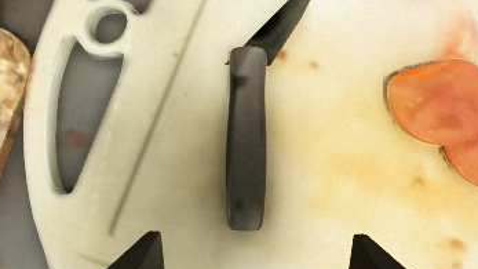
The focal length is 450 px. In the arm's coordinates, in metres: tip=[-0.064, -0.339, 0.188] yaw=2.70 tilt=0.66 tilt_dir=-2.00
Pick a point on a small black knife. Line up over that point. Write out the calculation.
Small black knife: at (244, 202)
Going straight down, the gripper lands at: (253, 226)
Gap right in the picture ≈ -0.004 m
Gap up in the picture ≈ 0.011 m
Picture right, in the arm's axes = (cos(yaw), sin(yaw)) = (cos(2.70), sin(2.70)) = (-0.904, 0.427)
Picture up, in the arm's axes = (-sin(yaw), cos(yaw)) = (-0.427, -0.904)
Move = gap right × picture right + gap up × picture up = -0.004 × (-0.904, 0.427) + 0.011 × (-0.427, -0.904) = (-0.001, -0.012) m
Target = tip + move = (-0.064, -0.339) + (-0.001, -0.012) = (-0.065, -0.351) m
Distance to move = √((-0.001)² + (-0.012)²) = 0.012 m
Already lined up (within 0.02 m)? 0.012 < 0.02, so yes
